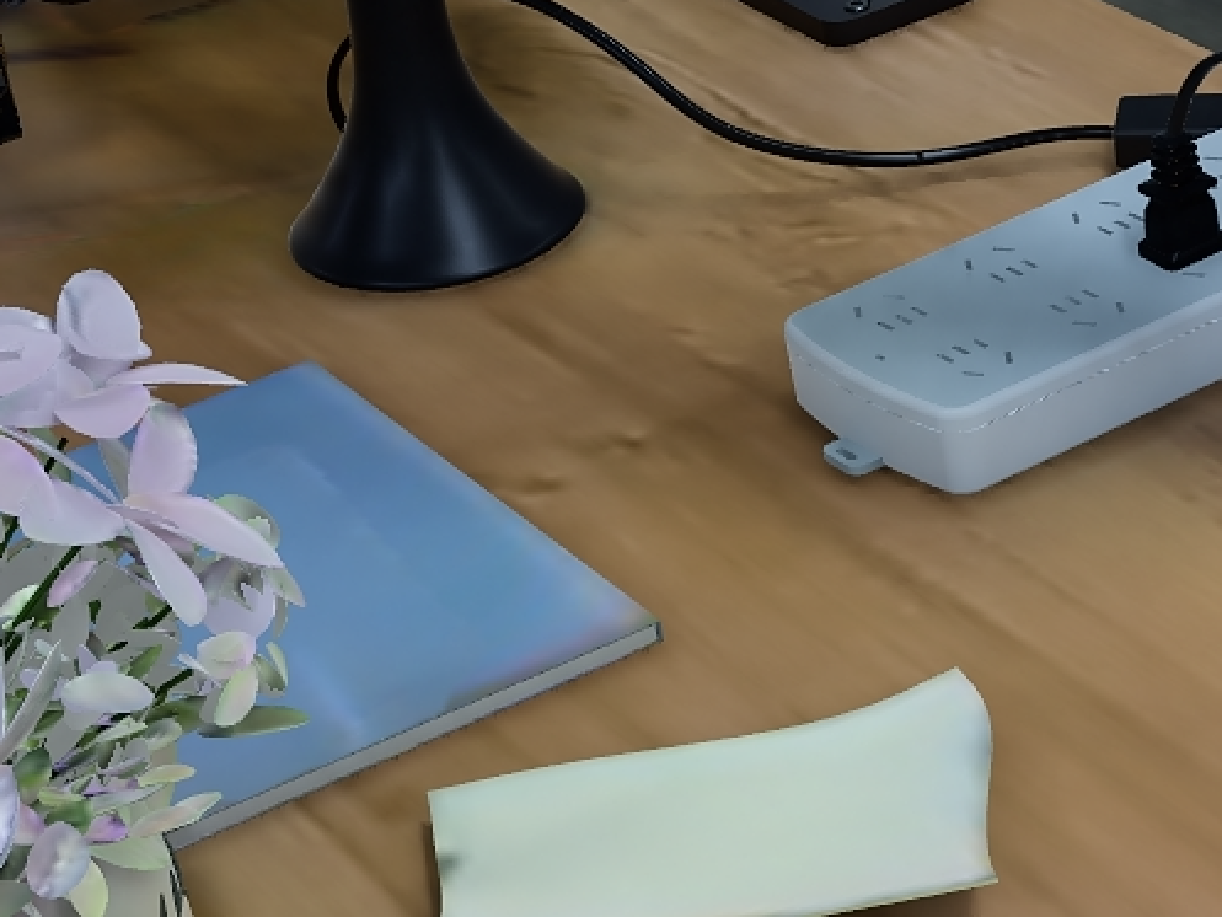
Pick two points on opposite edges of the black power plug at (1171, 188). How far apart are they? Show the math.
Actual span ≈ 4.2 cm
Endpoints: (1159, 133), (1188, 265)
Span in the image = √((1188 − 1159)² + (265 − 133)²) = 135 px
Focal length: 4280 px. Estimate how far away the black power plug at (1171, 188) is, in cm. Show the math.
Depth = focal length × actual span / span in the image = 4280 × 4.2 / 135 = 133.2 cm
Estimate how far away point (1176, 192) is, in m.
1.301
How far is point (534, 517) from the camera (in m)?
1.288
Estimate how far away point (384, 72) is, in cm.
142.9
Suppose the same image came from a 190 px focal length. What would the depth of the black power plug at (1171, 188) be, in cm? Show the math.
Depth = focal length × actual span / span in the image = 190 × 4.2 / 135 = 5.9 cm
